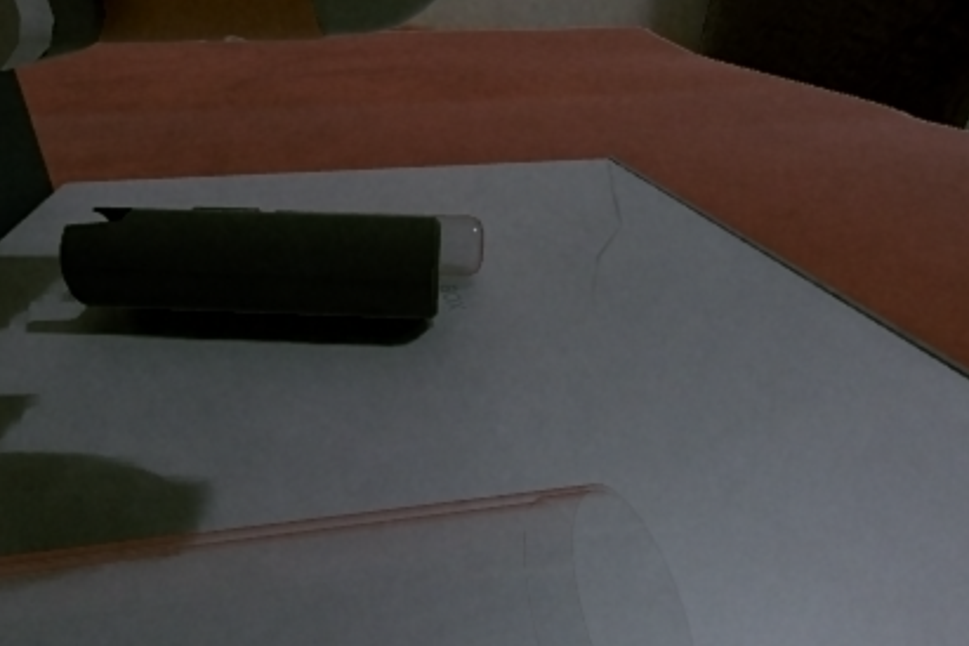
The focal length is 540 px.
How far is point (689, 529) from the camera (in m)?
0.088
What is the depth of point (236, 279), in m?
0.127
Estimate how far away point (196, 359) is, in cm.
12.6
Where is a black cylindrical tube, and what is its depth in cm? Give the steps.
Pixel: (279, 279)
Edges: (59, 257), (440, 267)
Apparent span = √((440 − 59)² + (267 − 257)²) = 381 px
Real span ≈ 9.0 cm
Depth = focal length × real span / apparent span = 540 × 9.0 / 381 = 12.8 cm
